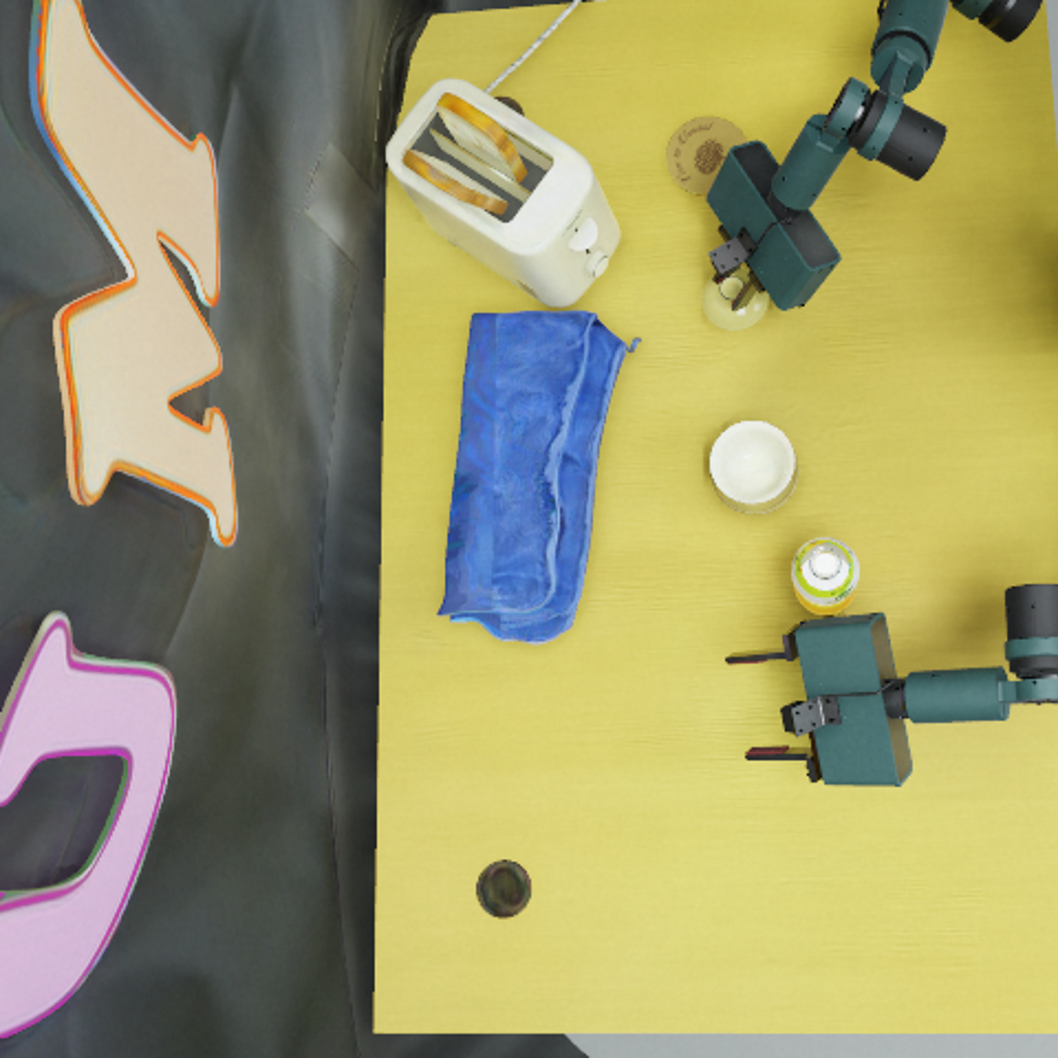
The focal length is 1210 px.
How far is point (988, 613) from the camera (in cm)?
129.0
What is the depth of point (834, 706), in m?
1.091
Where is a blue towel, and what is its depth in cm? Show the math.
Position in the image: (521, 499)
Edges: (518, 641), (557, 311)
Span in the image = sqrt((557 - 518)^2 + (641 - 311)^2) = 332 px
Physical span ≈ 37.1 cm
Distance = focal length * physical span / span in the image = 1210 * 37.1 / 332 = 135.2 cm
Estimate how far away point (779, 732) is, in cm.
129.0
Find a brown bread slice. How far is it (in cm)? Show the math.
Position in the image: (450, 179)
Edges: (405, 152), (503, 213)
Span in the image = sqrt((503 - 405)^2 + (213 - 152)^2) = 115 px
Physical span ≈ 12.0 cm
Distance = focal length * physical span / span in the image = 1210 * 12.0 / 115 = 126.3 cm
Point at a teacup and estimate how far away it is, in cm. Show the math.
Position in the image: (765, 459)
Edges: (722, 491), (782, 432)
Span in the image = sqrt((782 - 722)^2 + (491 - 432)^2) = 84 px
Physical span ≈ 8.9 cm
Distance = focal length * physical span / span in the image = 1210 * 8.9 / 84 = 128.2 cm
